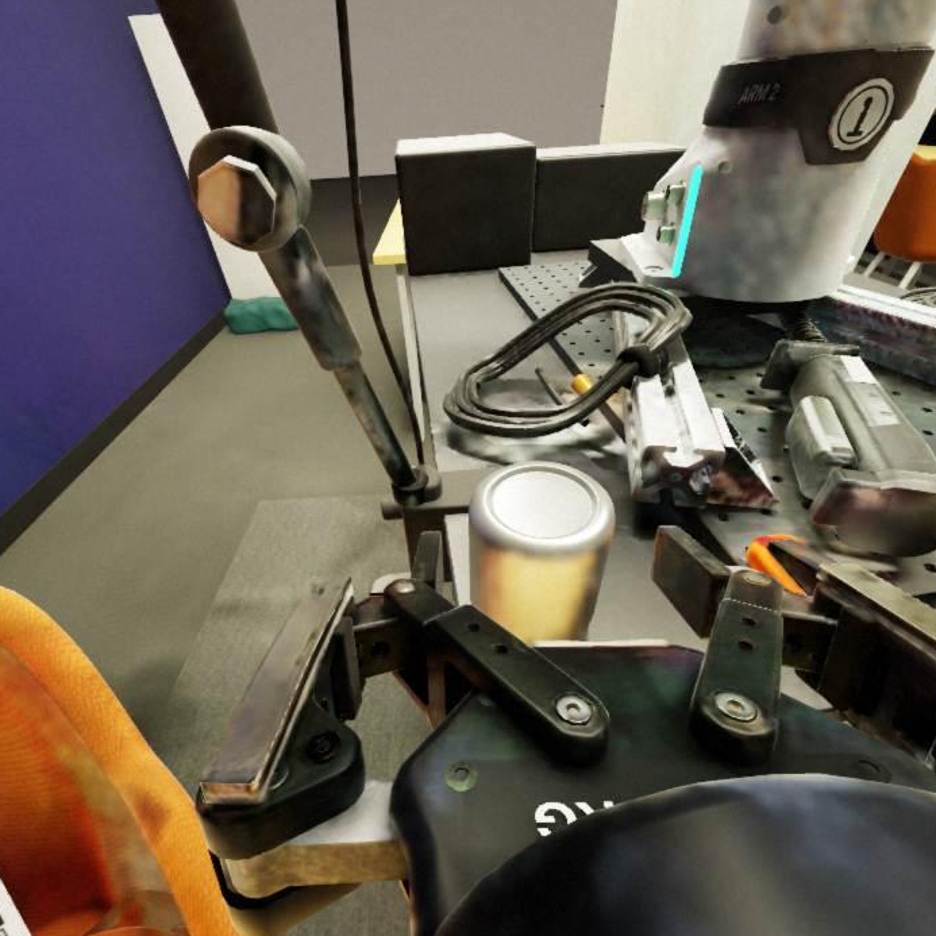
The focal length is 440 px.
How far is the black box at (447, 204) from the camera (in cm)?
62.0
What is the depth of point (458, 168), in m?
0.593
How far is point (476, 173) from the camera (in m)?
0.599
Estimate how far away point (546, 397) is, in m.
0.384
